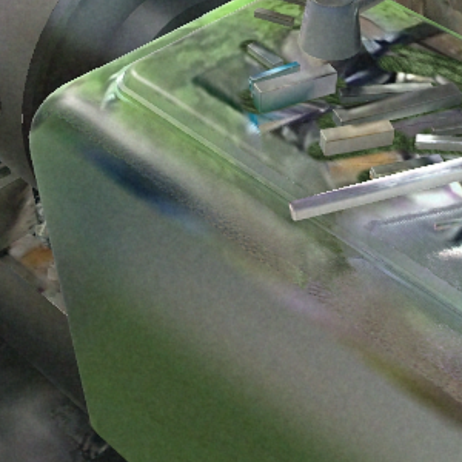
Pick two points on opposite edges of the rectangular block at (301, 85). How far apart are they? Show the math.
Actual span ≈ 7.5 cm
Opposite edges: (254, 99), (337, 76)
Span in pixels = √((337 - 254)² + (99 - 76)²) = 86 px
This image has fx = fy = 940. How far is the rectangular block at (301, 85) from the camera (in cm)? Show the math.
Depth = focal length · actual span / span in pixels = 940 · 7.5 / 86 = 82.0 cm
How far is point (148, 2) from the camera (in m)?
0.999
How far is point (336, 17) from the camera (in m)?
0.829
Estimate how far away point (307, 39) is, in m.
0.850
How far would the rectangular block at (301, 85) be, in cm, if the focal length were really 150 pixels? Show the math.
Depth = focal length · actual span / span in pixels = 150 · 7.5 / 86 = 13.1 cm
